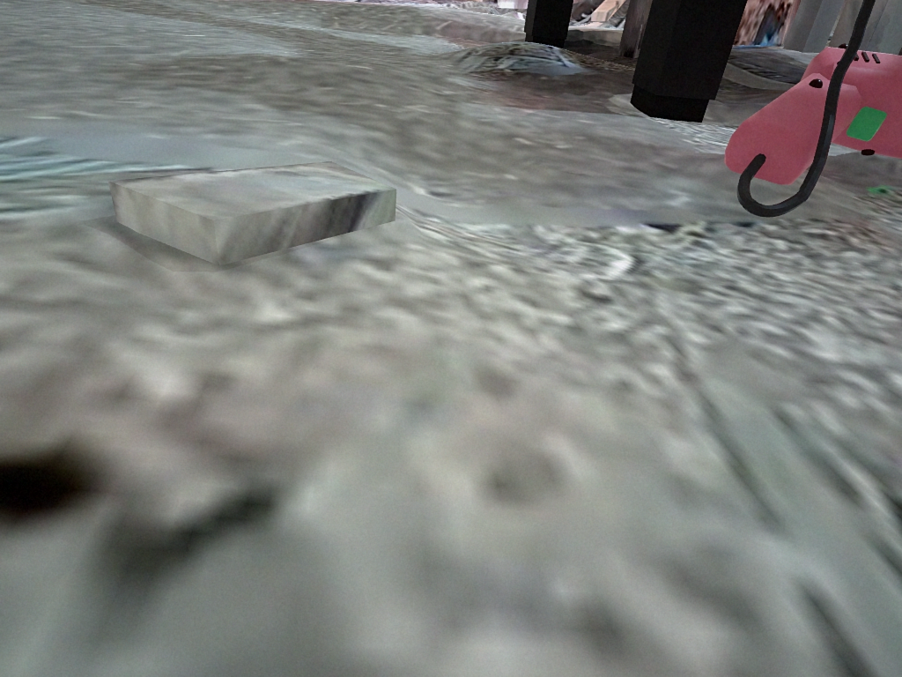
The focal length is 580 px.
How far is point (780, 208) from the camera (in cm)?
29.6
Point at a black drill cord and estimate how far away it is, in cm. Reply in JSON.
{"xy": [743, 182], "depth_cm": 31.5}
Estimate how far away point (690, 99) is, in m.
0.508
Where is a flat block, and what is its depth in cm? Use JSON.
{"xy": [222, 204], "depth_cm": 13.8}
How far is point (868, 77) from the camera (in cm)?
40.0
